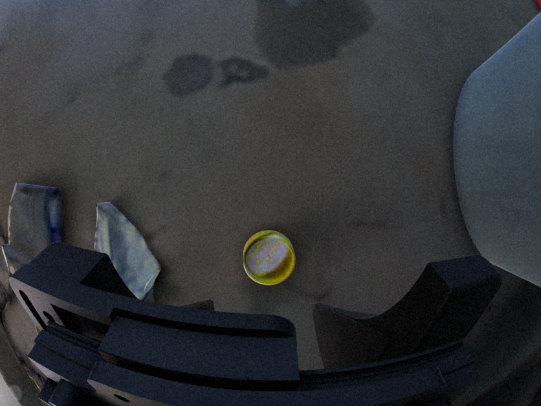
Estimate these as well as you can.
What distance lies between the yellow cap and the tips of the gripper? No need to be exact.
0.04 metres
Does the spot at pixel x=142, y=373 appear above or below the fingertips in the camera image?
Below
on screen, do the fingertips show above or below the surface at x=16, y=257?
Below
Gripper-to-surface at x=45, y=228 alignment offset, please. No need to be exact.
Left by 0.21 metres, up by 0.02 metres
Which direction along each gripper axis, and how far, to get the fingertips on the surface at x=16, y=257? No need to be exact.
Left by 0.26 metres, down by 0.01 metres, forward by 0.01 metres
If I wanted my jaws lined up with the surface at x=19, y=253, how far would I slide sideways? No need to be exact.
Left by 0.26 metres
